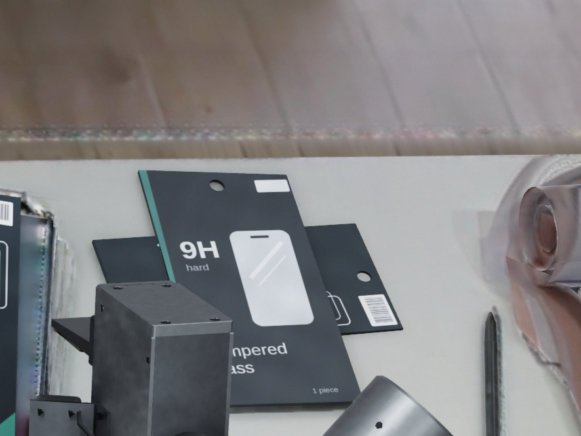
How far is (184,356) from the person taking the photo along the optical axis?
1445mm

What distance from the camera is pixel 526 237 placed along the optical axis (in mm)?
1895

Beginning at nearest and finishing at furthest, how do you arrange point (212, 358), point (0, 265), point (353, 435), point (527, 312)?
point (353, 435), point (212, 358), point (0, 265), point (527, 312)

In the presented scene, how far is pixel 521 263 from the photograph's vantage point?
1.850 m

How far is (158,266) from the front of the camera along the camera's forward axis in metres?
1.797

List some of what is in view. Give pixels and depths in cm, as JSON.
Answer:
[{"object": "dark pen", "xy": [492, 386], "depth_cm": 180.5}]

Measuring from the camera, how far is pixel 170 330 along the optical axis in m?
1.438

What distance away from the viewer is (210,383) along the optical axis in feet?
4.770

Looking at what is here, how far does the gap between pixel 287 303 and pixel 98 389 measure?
1.025 feet

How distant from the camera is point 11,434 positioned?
1639 millimetres

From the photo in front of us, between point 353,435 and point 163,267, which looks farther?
point 163,267

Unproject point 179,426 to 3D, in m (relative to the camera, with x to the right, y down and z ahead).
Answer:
(-0.055, 0.104, 1.452)

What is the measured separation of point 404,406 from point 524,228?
0.586m

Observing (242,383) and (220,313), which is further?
(242,383)

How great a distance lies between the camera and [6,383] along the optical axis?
5.455 feet

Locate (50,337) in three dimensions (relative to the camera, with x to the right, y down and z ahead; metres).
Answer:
(-0.141, 0.070, 1.711)

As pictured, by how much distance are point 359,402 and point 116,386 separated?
190mm

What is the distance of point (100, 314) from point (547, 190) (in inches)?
17.68
